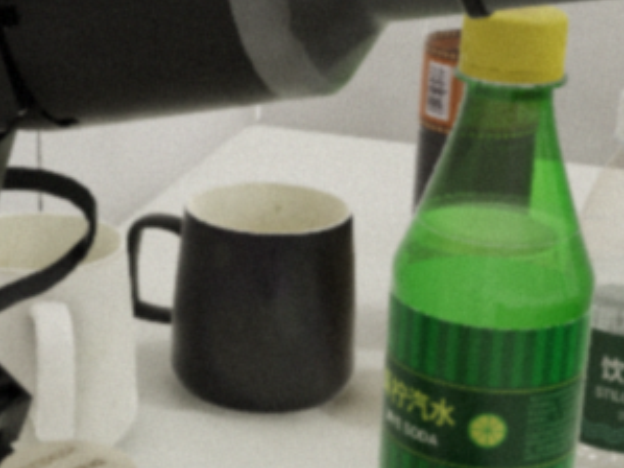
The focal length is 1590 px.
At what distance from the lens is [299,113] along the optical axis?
127.1 cm

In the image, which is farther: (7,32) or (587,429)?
(587,429)

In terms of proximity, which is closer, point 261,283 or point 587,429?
point 587,429

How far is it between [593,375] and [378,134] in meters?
0.609

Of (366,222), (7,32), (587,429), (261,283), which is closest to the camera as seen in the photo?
(7,32)

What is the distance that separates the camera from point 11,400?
471 mm

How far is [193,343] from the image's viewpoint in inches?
30.07

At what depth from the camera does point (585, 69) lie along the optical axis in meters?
1.225

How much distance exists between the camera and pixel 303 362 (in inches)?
29.79

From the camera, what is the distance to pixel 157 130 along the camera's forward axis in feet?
3.477

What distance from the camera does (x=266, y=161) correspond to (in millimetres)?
1165

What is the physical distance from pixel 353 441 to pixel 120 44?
464 millimetres

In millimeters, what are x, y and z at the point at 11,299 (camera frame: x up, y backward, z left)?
(-18, -425, 81)

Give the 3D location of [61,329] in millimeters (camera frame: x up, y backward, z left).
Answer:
(-40, -657, 104)

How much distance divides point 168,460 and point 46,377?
0.085 metres

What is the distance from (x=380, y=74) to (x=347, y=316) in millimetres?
507

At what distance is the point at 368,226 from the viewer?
1.037 m
